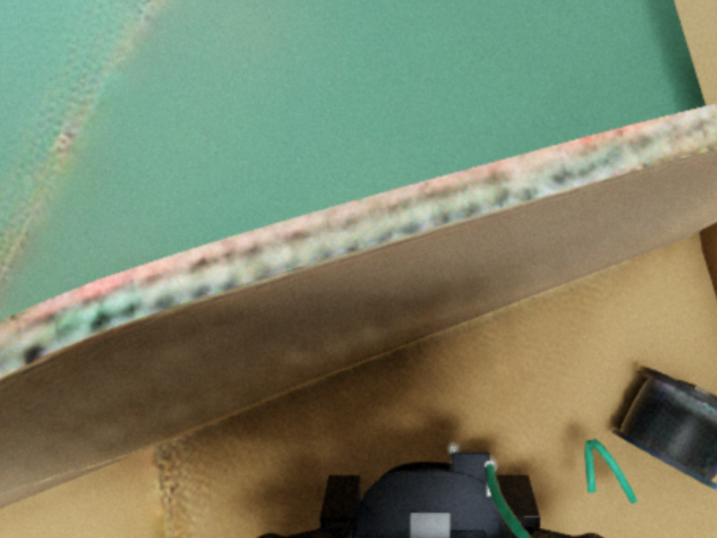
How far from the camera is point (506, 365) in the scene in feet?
0.83

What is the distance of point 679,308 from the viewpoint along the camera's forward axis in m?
0.26

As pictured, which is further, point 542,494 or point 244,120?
point 244,120

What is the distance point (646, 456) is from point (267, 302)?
17.2 cm

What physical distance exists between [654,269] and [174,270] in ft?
0.63

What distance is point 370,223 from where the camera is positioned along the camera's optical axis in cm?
11.0

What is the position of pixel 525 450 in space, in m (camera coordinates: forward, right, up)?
(0.250, 0.051, -0.056)

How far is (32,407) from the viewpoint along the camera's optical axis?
12.6 centimetres

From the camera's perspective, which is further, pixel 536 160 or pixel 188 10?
pixel 188 10

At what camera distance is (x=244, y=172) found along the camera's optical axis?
1.024ft

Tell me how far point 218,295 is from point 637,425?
161mm

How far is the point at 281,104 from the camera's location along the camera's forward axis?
1.038 ft

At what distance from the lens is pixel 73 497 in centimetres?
24.9

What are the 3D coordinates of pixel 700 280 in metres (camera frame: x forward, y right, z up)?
(0.257, 0.109, -0.004)

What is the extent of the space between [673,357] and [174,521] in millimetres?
161

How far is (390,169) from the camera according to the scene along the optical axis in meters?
0.31

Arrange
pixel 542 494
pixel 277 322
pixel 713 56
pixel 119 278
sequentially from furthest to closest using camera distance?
pixel 713 56
pixel 542 494
pixel 277 322
pixel 119 278

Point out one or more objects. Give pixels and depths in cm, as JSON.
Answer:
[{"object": "coil component", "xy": [664, 407], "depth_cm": 22.6}, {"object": "black component", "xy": [447, 507], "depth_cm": 19.1}]
